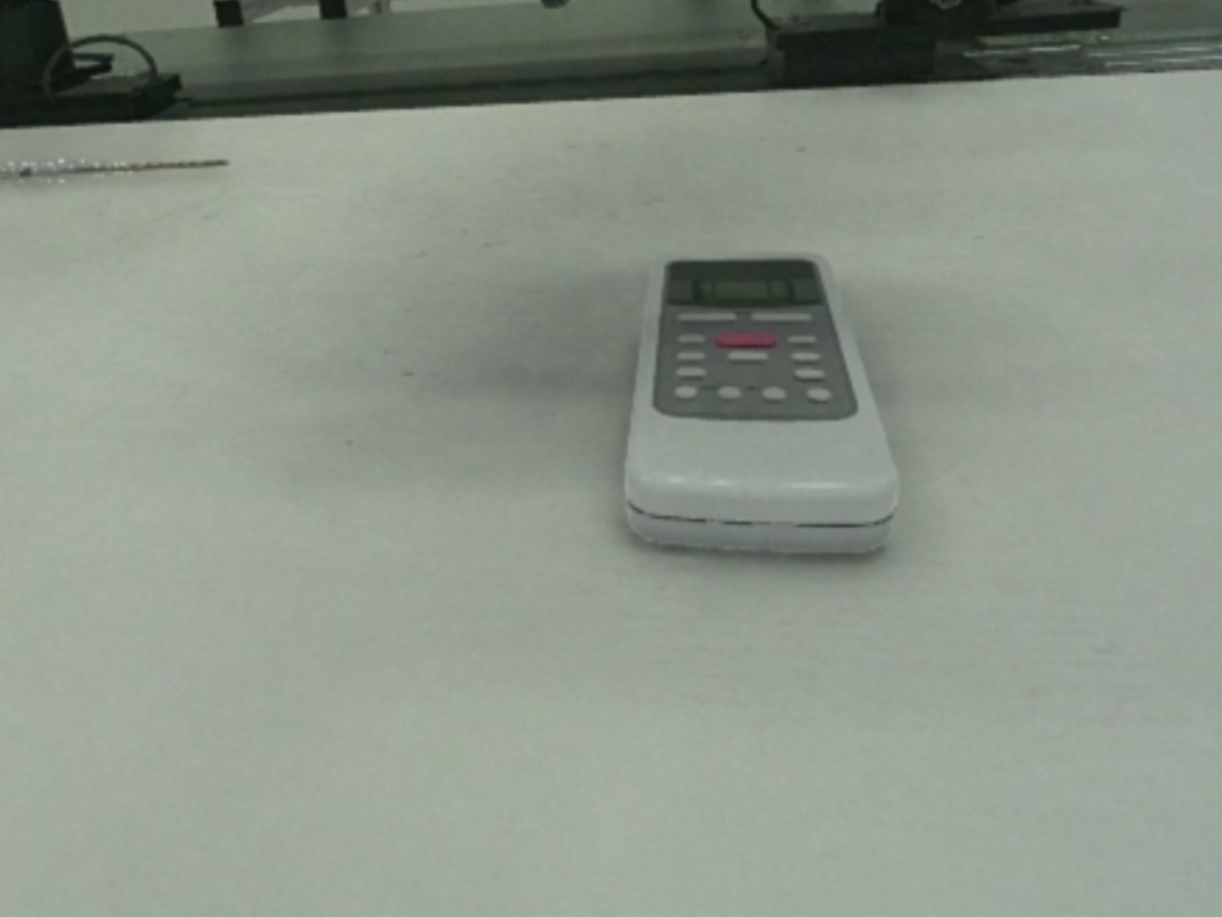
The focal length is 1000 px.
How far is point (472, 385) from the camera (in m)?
0.279
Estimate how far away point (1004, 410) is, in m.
0.245
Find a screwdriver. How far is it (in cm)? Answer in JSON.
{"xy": [54, 172], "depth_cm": 52.2}
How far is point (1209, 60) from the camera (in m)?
0.602
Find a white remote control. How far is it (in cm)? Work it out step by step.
Pixel: (749, 388)
Endpoints: (636, 388), (868, 388)
Span in the image = 868 - 636 = 232 px
Real span: about 5.2 cm
Distance = focal length * real span / span in the image = 1000 * 5.2 / 232 = 22.4 cm
